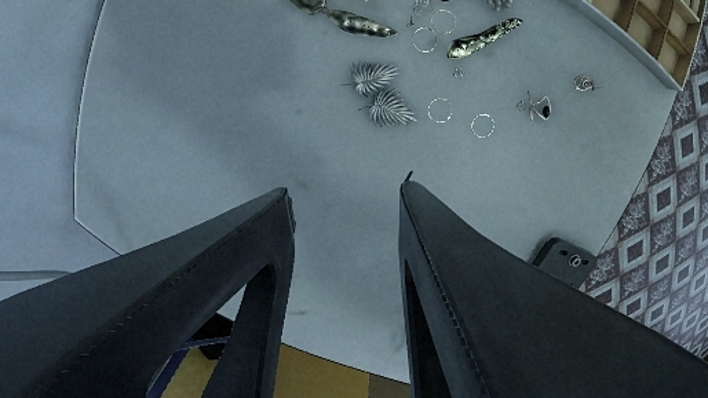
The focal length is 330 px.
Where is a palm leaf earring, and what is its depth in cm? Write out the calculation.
Location: (380, 73)
Edges: (351, 79), (392, 79)
Span in pixels = 392 − 351 = 41 px
Actual span ≈ 3.2 cm
Distance from the camera = focal length × actual span ÷ span in pixels = 330 × 3.2 ÷ 41 = 25.8 cm
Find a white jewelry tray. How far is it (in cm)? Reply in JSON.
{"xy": [668, 37], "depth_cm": 22.1}
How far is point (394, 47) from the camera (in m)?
0.244
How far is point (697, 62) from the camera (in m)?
0.928
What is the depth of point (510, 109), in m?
0.256
